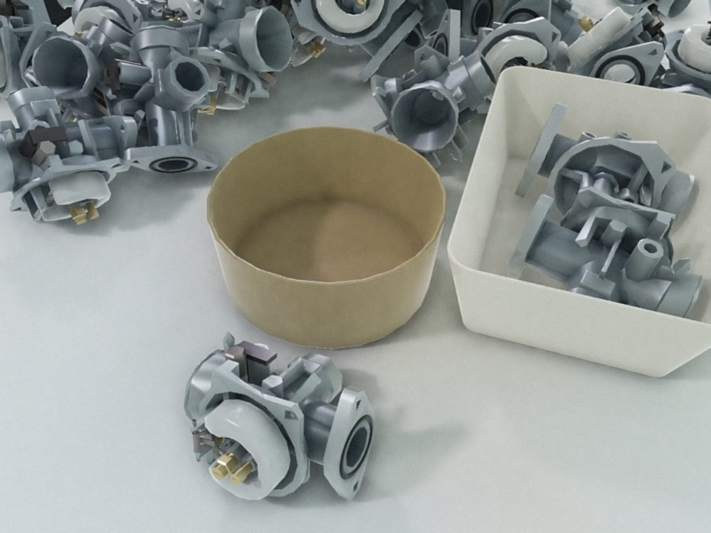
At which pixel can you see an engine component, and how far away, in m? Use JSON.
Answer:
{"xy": [269, 435], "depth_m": 0.235}

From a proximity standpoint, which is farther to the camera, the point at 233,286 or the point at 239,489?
the point at 233,286

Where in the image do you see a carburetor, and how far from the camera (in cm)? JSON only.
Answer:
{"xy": [51, 184], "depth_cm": 33.8}

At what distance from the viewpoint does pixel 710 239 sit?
0.311 metres

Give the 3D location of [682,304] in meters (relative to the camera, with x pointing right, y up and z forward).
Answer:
(0.141, -0.016, 0.285)

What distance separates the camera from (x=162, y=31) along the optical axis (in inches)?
14.88

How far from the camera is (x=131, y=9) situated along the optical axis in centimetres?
43.6

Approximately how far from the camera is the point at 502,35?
422 mm

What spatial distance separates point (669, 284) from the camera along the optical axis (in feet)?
0.947

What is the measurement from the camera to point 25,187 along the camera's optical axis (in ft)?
1.091

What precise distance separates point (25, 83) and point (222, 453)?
313mm

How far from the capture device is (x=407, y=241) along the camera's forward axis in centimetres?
35.9

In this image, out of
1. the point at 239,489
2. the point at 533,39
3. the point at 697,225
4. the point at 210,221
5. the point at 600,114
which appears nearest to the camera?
the point at 239,489

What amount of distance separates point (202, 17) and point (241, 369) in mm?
254

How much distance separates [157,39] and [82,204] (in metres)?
0.103

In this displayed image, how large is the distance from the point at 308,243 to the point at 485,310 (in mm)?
108

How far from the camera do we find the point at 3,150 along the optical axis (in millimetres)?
326

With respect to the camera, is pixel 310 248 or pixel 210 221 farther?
pixel 310 248

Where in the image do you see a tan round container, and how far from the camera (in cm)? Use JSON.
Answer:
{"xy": [295, 228], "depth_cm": 36.4}

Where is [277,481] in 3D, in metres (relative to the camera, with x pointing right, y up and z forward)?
(-0.028, -0.079, 0.241)
